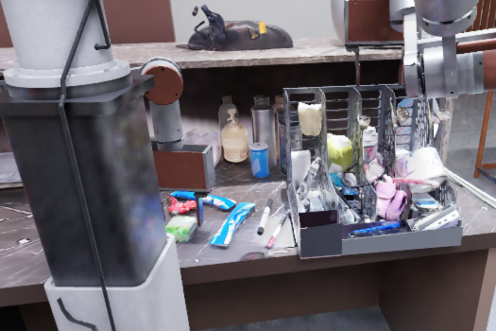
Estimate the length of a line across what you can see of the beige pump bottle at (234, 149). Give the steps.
True size ≈ 11.1 cm
Edge pixels: (233, 125), (236, 164)
Apparent size = √((236 - 233)² + (164 - 125)²) = 39 px
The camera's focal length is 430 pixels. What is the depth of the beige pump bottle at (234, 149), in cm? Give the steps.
Distance = focal length × true size / apparent size = 430 × 11.1 / 39 = 122.4 cm
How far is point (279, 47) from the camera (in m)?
1.11
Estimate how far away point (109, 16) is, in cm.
120.4
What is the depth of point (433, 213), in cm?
85.7
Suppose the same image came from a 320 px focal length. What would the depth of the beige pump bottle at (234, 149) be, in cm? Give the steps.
Distance = focal length × true size / apparent size = 320 × 11.1 / 39 = 91.1 cm
